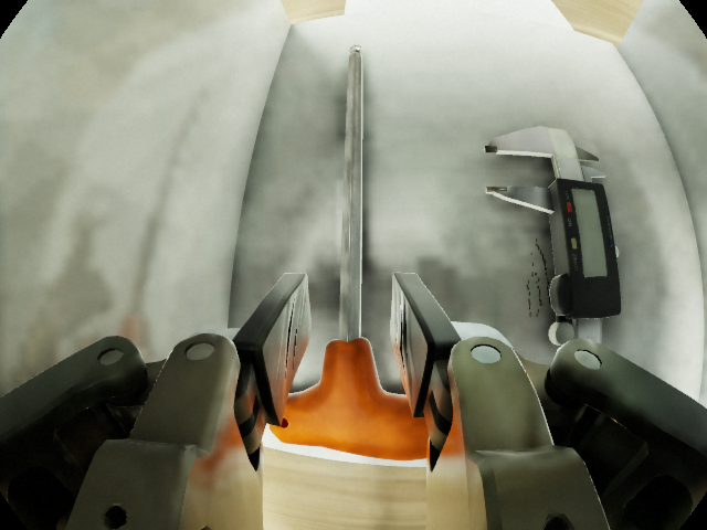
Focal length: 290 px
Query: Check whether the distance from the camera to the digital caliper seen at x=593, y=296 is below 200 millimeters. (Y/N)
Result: Y.
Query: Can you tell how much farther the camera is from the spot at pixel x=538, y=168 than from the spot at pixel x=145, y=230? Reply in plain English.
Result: 39 millimeters.
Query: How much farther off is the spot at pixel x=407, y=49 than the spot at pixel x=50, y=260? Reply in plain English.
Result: The spot at pixel x=407, y=49 is 105 millimeters farther back.
